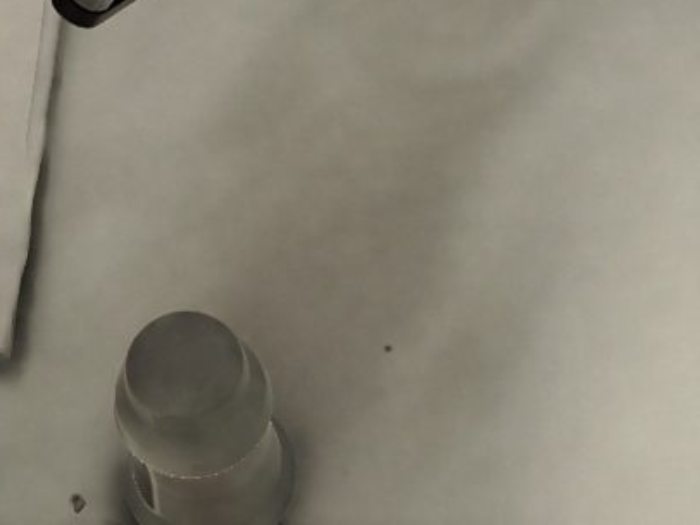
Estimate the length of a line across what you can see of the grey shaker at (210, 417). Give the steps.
Physical span ≈ 3.9 cm
Edge pixels: (115, 417), (274, 417)
Span in the image = 274 − 115 = 159 px
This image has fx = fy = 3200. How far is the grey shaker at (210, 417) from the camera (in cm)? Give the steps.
Depth = focal length × physical span / span in the image = 3200 × 3.9 / 159 = 78.5 cm
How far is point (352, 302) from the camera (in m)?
0.84
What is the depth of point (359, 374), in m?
0.83
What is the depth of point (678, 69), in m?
0.87
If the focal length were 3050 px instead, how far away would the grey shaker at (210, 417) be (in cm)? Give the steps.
Depth = focal length × physical span / span in the image = 3050 × 3.9 / 159 = 74.8 cm
